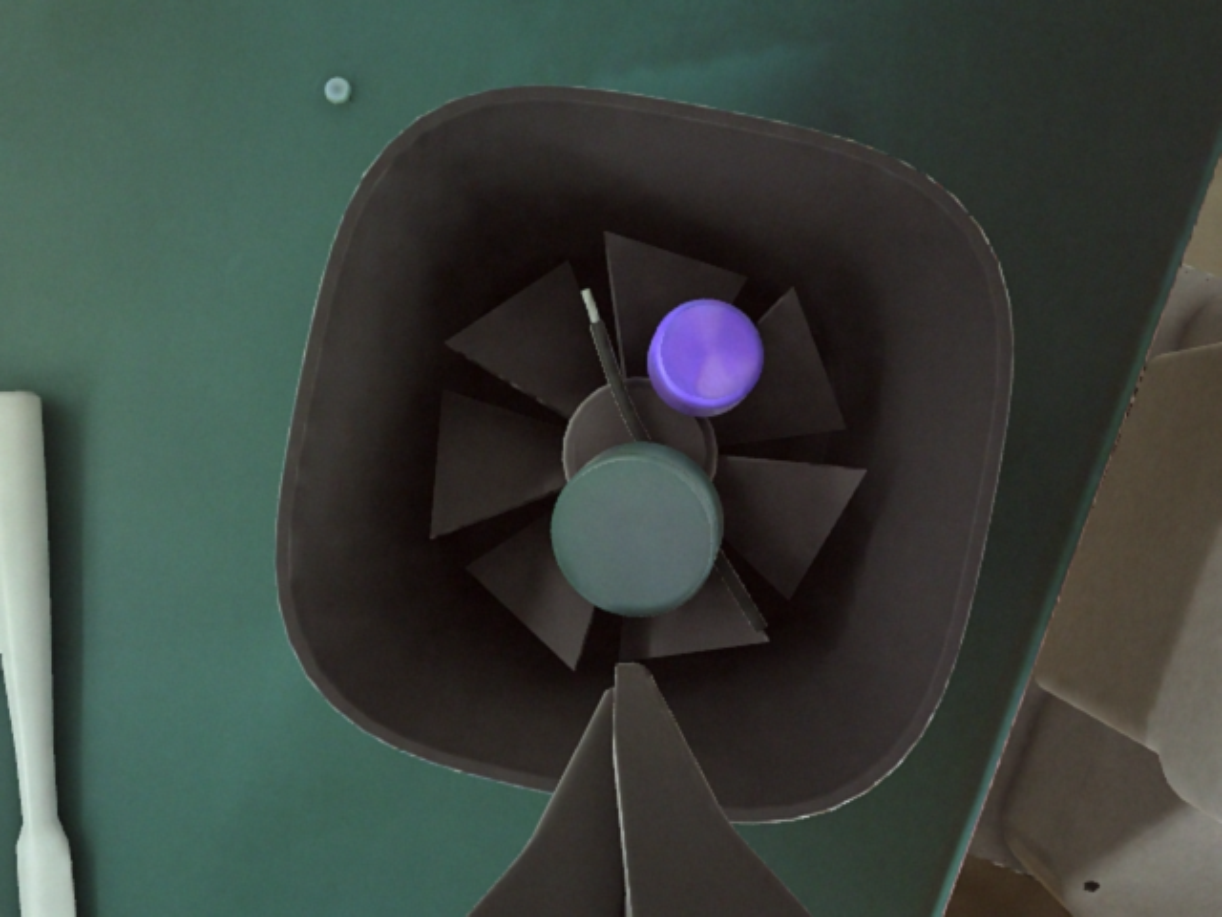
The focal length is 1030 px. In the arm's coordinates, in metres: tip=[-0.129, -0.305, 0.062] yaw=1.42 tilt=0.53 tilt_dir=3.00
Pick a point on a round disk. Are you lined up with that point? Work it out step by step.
Round disk: pixel (657, 524)
Where the gripper would land: (629, 583)
Gap right in the image ~ 0.006 m
Gap up in the image ~ 0.014 m
Image right, in the arm's axes = (cos(yaw), sin(yaw)) = (cos(1.42), sin(1.42)) = (0.150, 0.989)
Image up, in the arm's axes = (-sin(yaw), cos(yaw)) = (-0.989, 0.150)
Move = gap right * image right + gap up * image up = 0.006 * (0.150, 0.989) + 0.014 * (-0.989, 0.150) = (-0.013, 0.008) m
Target = tip + move = (-0.129, -0.305) + (-0.013, 0.008) = (-0.142, -0.297) m
Length of the move = sqrt((-0.013)**2 + 0.008**2) = 0.015 m
Lined up (within 0.02 m)? 0.015 < 0.02, so yes
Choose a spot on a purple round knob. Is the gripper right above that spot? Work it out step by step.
Purple round knob: pixel (718, 350)
Where the gripper would land: (629, 583)
Gap right in the image ~ 0.020 m
Gap up in the image ~ 0.054 m
Image right, in the arm's axes = (cos(yaw), sin(yaw)) = (cos(1.42), sin(1.42)) = (0.150, 0.989)
Image up, in the arm's axes = (-sin(yaw), cos(yaw)) = (-0.989, 0.150)
Move = gap right * image right + gap up * image up = 0.020 * (0.150, 0.989) + 0.054 * (-0.989, 0.150) = (-0.050, 0.028) m
Target = tip + move = (-0.129, -0.305) + (-0.050, 0.028) = (-0.179, -0.277) m
Length of the move = sqrt((-0.050)**2 + 0.028**2) = 0.057 m
Lined up (within 0.02 m)? 0.057 >= 0.02, so no
